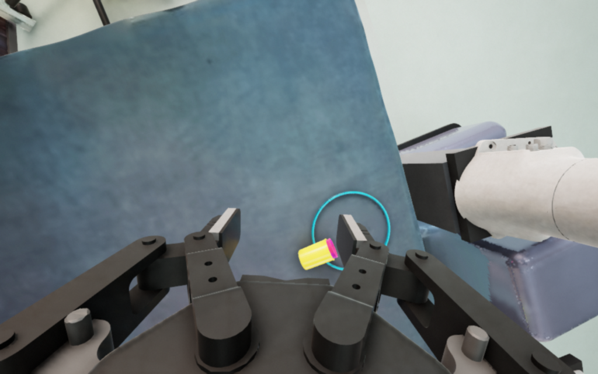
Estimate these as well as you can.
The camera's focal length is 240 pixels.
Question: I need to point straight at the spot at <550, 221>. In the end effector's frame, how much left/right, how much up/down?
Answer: right 33.2 centimetres, then down 6.0 centimetres

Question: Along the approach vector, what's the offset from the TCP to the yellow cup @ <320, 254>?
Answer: approximately 20.2 centimetres

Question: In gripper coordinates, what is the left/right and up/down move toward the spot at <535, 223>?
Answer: right 33.4 centimetres, then down 7.1 centimetres

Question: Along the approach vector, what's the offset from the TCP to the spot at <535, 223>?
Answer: approximately 16.2 centimetres

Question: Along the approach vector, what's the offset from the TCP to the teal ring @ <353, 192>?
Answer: approximately 26.1 centimetres

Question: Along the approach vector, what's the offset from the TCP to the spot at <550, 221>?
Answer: approximately 14.3 centimetres

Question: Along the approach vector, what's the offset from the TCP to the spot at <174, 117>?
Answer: approximately 25.3 centimetres

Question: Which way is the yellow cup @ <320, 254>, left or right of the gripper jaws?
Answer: right

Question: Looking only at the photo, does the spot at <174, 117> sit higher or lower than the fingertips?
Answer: higher

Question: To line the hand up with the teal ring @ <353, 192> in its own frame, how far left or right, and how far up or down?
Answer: right 10.4 centimetres, then down 5.4 centimetres

